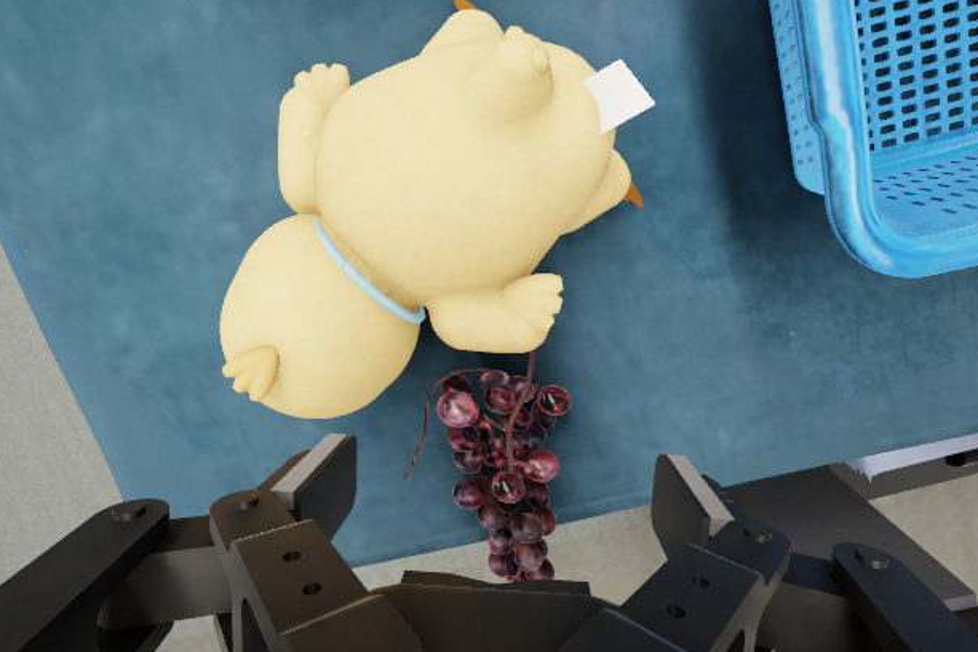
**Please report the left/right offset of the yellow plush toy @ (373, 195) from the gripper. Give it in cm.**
Left by 5.5 centimetres

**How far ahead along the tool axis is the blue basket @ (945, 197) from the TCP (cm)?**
8.3 centimetres

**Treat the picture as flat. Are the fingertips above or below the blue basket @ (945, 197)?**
Below

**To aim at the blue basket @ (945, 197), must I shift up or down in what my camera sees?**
Up

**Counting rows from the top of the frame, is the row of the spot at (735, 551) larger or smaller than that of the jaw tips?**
Larger

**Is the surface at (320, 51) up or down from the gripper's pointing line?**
Up

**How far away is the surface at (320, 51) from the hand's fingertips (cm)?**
26.2 centimetres

